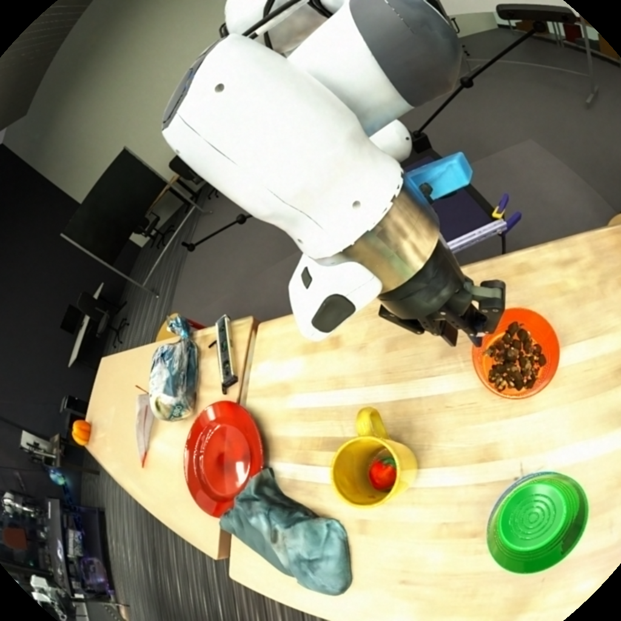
- Could you check which is nearer to the camera, the spot at column 426, row 453 or the silver spirit level at pixel column 224, row 341? Format: JSON
- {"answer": "spot at column 426, row 453"}
- Camera distance of the spot at column 304, row 2? Use inches. Format: JSON
- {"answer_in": 4.5}
- In terms of depth, which comes first from the camera: the blue white bread bag at pixel column 178, row 375 or the green bowl at pixel column 539, row 510? Format: JSON
- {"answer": "green bowl"}
- Along the viewing direction, how far away is the red plate at pixel column 221, row 438? Use inches. Format: JSON
- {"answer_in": 21.3}
